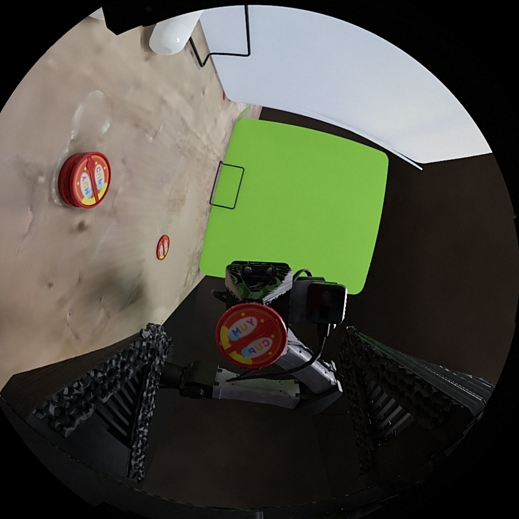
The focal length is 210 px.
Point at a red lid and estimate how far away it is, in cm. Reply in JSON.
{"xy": [251, 337], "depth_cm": 13.4}
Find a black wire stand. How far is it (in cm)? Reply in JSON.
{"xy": [216, 53], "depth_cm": 23.4}
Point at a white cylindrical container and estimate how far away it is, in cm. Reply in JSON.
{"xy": [175, 45], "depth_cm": 11.6}
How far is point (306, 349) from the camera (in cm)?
35.5
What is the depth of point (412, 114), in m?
0.265
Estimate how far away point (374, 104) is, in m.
0.299
